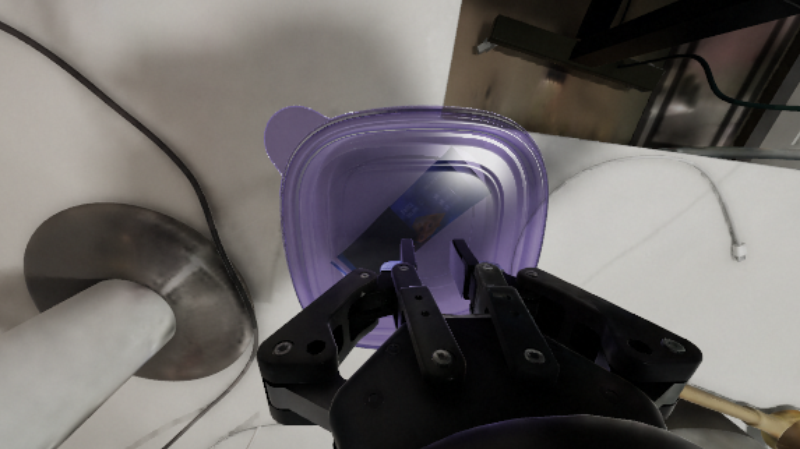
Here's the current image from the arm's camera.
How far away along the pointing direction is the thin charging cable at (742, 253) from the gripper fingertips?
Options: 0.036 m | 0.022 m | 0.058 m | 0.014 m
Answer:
0.058 m
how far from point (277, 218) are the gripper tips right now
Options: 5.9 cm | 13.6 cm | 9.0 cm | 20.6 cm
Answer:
13.6 cm
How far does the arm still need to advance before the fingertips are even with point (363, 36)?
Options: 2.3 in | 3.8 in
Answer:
2.3 in
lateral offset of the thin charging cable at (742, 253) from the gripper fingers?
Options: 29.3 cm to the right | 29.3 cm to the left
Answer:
29.3 cm to the right
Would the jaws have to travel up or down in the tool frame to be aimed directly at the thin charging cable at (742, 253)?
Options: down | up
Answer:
down
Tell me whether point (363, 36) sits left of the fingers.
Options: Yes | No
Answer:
Yes
